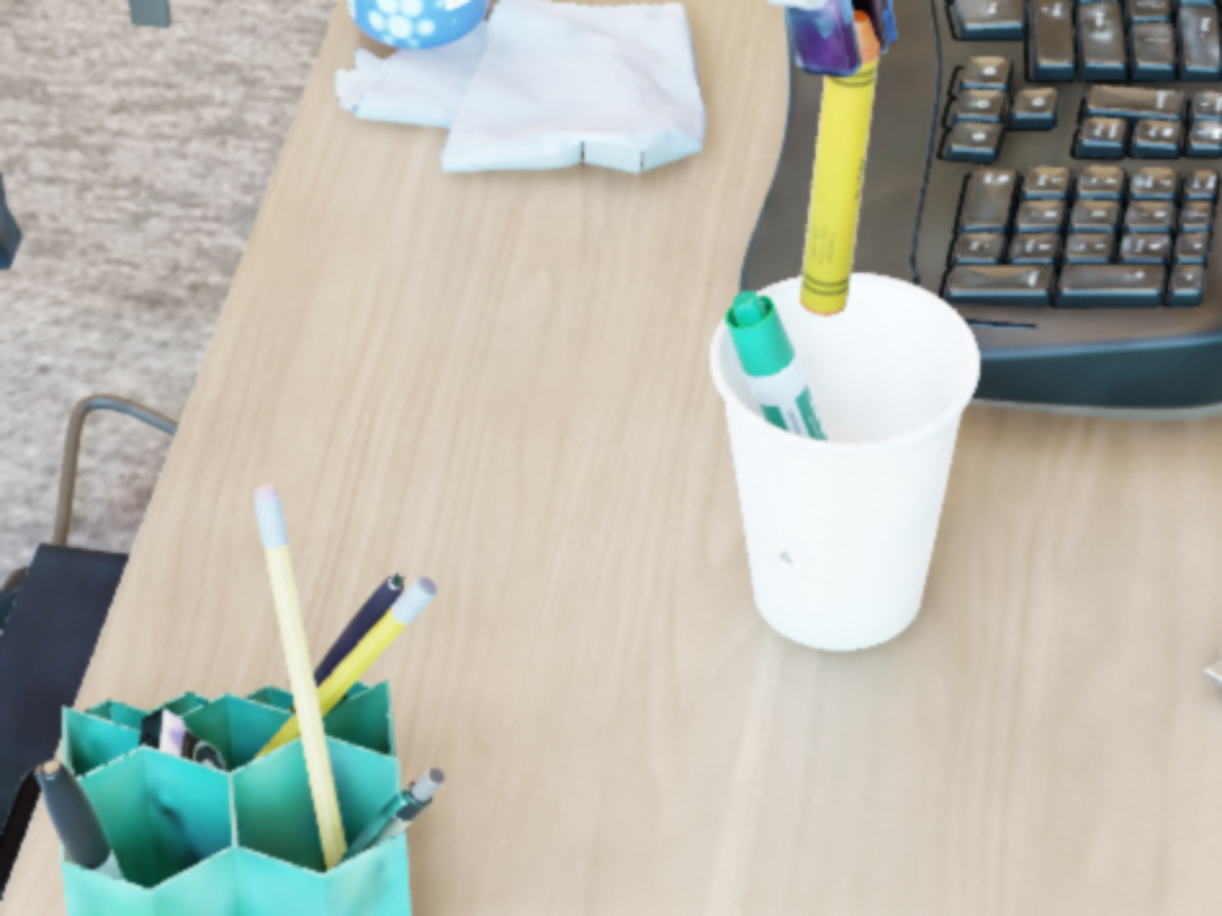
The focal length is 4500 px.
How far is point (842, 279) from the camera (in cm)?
145.1
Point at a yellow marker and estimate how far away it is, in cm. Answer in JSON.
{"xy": [827, 281], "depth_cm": 145.0}
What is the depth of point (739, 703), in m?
1.514
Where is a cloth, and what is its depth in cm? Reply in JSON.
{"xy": [502, 88], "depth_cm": 174.9}
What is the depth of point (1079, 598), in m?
1.558
